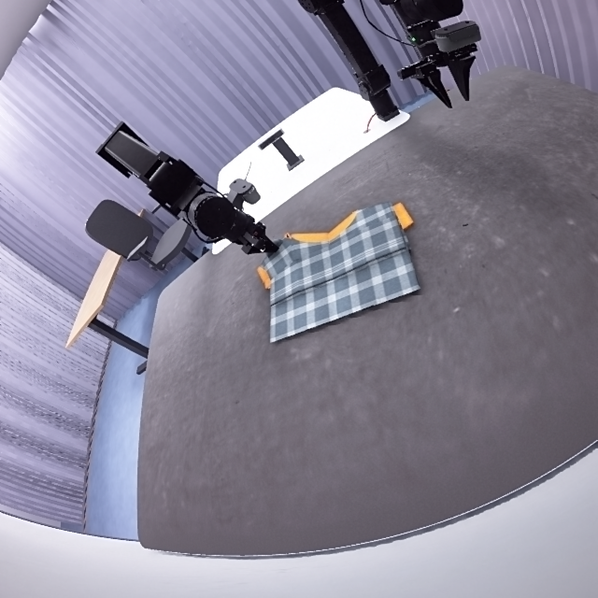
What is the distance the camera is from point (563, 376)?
22.8 cm

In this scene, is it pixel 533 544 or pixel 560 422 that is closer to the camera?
pixel 533 544

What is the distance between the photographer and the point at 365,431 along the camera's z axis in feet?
1.118

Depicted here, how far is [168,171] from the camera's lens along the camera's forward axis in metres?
0.399

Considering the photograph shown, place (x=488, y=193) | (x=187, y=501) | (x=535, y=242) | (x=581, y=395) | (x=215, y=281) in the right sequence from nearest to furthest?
(x=581, y=395), (x=535, y=242), (x=488, y=193), (x=187, y=501), (x=215, y=281)

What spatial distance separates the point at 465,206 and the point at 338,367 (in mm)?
324

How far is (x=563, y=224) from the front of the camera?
0.297m

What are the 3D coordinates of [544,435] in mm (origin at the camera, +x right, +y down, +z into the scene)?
(250, 140, 213)

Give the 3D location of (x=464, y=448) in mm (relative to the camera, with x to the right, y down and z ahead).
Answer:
(177, 160, 261)

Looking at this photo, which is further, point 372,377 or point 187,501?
point 187,501

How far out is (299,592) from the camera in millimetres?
109

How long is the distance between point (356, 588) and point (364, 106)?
3.562 feet

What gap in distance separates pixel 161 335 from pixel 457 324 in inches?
29.51

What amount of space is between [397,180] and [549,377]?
1.479ft

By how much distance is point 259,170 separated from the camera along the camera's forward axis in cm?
101.3

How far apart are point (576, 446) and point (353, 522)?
261 millimetres

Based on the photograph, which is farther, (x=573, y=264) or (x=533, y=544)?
(x=573, y=264)

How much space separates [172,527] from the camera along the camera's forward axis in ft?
1.357

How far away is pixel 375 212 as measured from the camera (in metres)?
0.517

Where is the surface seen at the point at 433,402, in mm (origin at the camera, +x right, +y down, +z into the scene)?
(155, 119, 311)

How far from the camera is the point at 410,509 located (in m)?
0.256

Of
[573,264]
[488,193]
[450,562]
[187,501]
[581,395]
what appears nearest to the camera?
[450,562]

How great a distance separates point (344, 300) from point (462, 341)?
0.629ft
